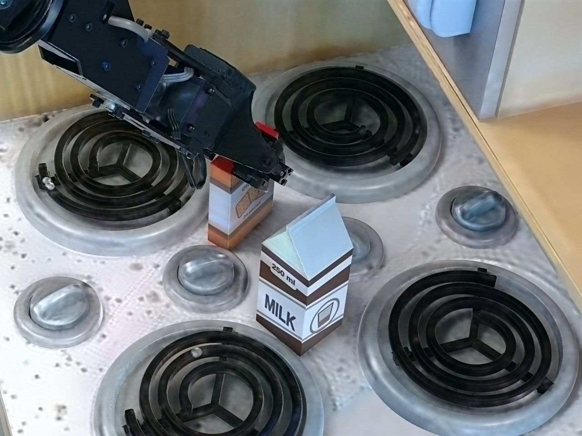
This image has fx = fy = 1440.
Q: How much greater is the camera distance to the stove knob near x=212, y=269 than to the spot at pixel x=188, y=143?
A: 5.9 in
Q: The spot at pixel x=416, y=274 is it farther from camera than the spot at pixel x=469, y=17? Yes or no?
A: Yes
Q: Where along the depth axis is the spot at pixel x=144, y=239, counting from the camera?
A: 36.3 in
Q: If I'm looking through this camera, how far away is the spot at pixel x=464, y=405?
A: 33.3 in
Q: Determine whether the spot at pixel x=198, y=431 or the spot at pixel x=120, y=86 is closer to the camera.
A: The spot at pixel x=120, y=86
